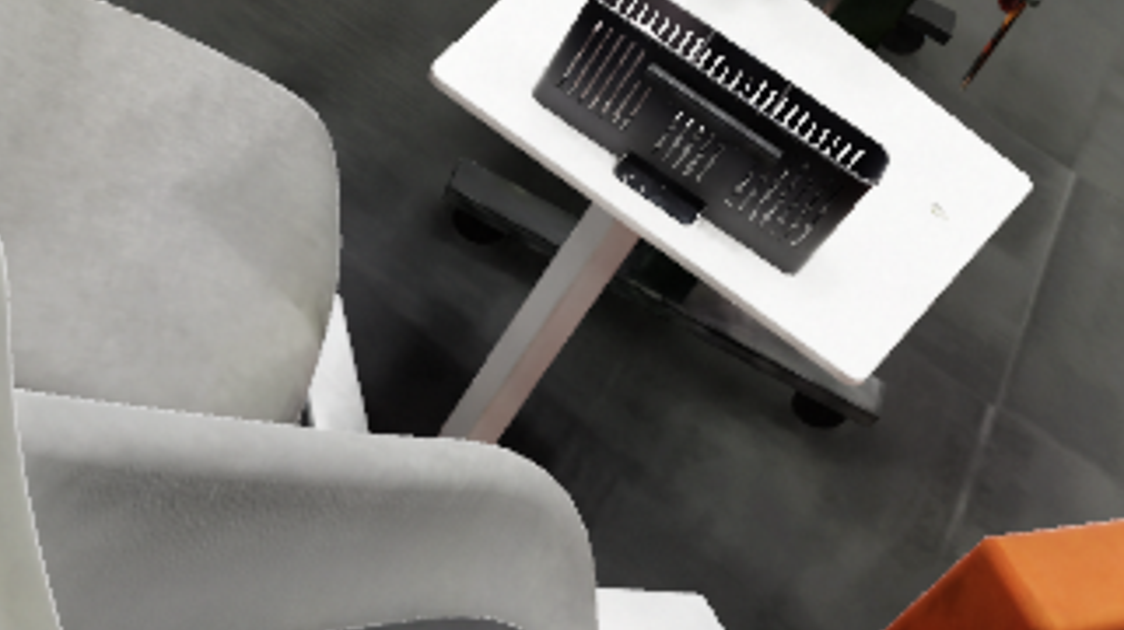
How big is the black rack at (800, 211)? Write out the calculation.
True span ≈ 25.4 cm
Opposite edges: (577, 17), (854, 209)
Span in pixels = √((854 - 577)² + (209 - 17)²) = 337 px
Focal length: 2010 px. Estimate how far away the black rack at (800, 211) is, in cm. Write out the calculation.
Depth = focal length × true span / span in pixels = 2010 × 25.4 / 337 = 151.5 cm
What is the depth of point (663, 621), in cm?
216.8
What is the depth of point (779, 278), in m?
1.567
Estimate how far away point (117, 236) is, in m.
1.692
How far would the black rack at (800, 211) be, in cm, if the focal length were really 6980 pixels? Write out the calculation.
Depth = focal length × true span / span in pixels = 6980 × 25.4 / 337 = 526.1 cm
